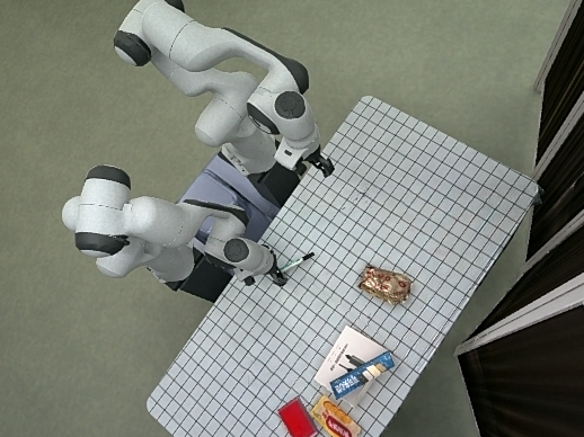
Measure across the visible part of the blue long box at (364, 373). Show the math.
Actual size: about 20.4 cm
Edges: (332, 391), (392, 358)
Size in pixels = sqrt((392 - 332)^2 + (391 - 358)^2) = 68 px
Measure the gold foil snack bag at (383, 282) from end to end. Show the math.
Actual size: about 16.0 cm
Edges: (363, 273), (409, 294)
Size in pixels = sqrt((409 - 363)^2 + (294 - 273)^2) = 51 px
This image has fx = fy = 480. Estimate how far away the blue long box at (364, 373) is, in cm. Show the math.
Depth = focal length * actual size / size in pixels = 480 * 20.4 / 68 = 144.0 cm
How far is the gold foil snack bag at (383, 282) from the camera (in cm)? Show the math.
Depth = focal length * actual size / size in pixels = 480 * 16.0 / 51 = 150.6 cm
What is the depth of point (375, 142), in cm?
172.8
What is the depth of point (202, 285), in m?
1.887
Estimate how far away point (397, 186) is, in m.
1.669
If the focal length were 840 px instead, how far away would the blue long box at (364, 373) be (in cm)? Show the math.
Depth = focal length * actual size / size in pixels = 840 * 20.4 / 68 = 252.0 cm
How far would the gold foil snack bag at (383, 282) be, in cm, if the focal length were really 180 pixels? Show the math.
Depth = focal length * actual size / size in pixels = 180 * 16.0 / 51 = 56.5 cm
